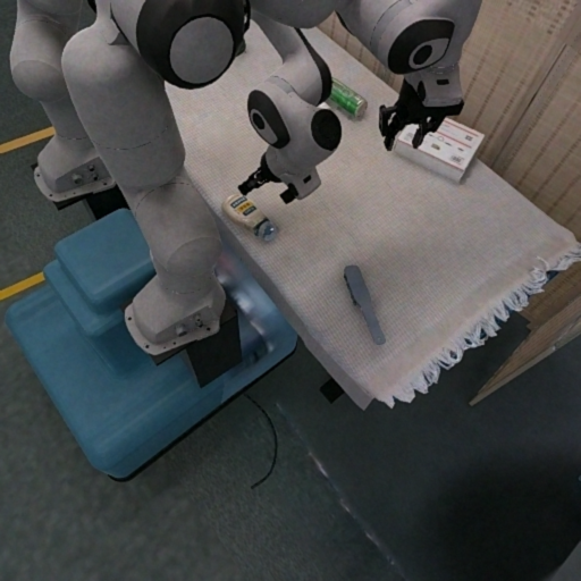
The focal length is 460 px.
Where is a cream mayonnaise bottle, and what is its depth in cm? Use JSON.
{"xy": [246, 216], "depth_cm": 112.1}
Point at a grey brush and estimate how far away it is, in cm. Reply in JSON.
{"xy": [359, 285], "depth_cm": 106.2}
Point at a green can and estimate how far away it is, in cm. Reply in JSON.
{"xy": [359, 102], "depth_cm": 132.7}
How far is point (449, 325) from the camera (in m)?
1.06
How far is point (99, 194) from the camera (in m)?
1.22
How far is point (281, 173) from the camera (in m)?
0.93
